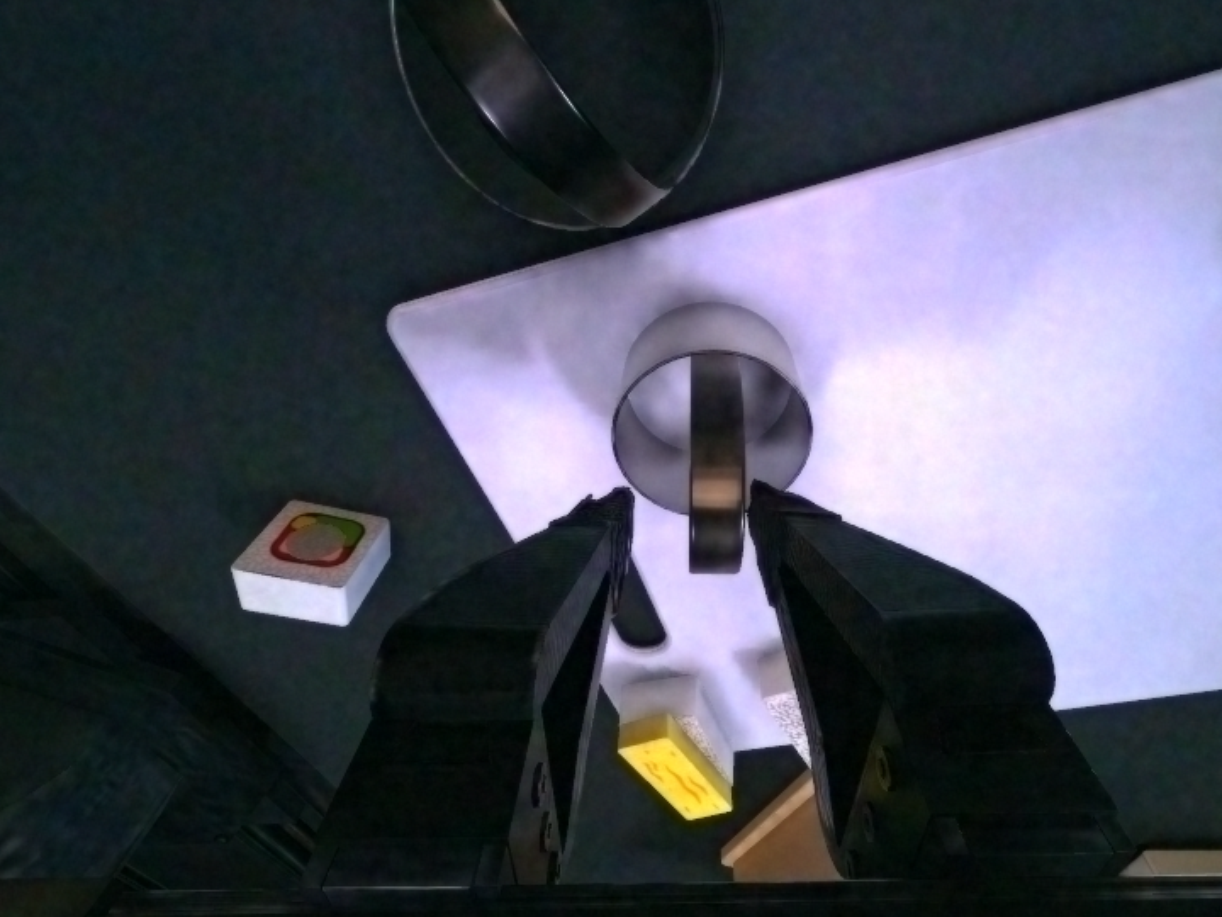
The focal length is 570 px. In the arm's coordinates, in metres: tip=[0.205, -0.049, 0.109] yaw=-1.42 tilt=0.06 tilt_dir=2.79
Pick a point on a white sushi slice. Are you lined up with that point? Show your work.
White sushi slice: at (274, 573)
Going straight down, the gripper lands at: (691, 393)
Error right in the image ≈ -0.140 m
Error up in the image ≈ -0.057 m
Image right, in the arm's axes = (cos(yaw), sin(yaw)) = (cos(-1.42), sin(-1.42)) = (0.150, -0.989)
Image up, in the arm's axes = (-sin(yaw), cos(yaw)) = (0.989, 0.150)
Move = error right × image right + error up × image up = -0.140 × (0.150, -0.989) + (-0.057) × (0.989, 0.150) = (-0.077, 0.130) m
Goal = tip + move = (0.205, -0.049) + (-0.077, 0.130) = (0.128, 0.081) m
Length of the move = √((-0.077)² + 0.130²) = 0.151 m
Lined up (within 0.02 m)? 0.151 ≥ 0.02, so no
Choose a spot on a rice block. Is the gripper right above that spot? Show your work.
Rice block: at (681, 703)
Going straight down, the gripper lands at: (691, 393)
Error right in the image ≈ -0.001 m
Error up in the image ≈ -0.152 m
Image right, in the arm's axes = (cos(yaw), sin(yaw)) = (cos(-1.42), sin(-1.42)) = (0.150, -0.989)
Image up, in the arm's axes = (-sin(yaw), cos(yaw)) = (0.989, 0.150)
Move = error right × image right + error up × image up = -0.001 × (0.150, -0.989) + (-0.152) × (0.989, 0.150) = (-0.150, -0.022) m
Goal = tip + move = (0.205, -0.049) + (-0.150, -0.022) = (0.055, -0.071) m
Length of the move = √((-0.150)² + (-0.022)²) = 0.152 m
Lined up (within 0.02 m)? 0.152 ≥ 0.02, so no
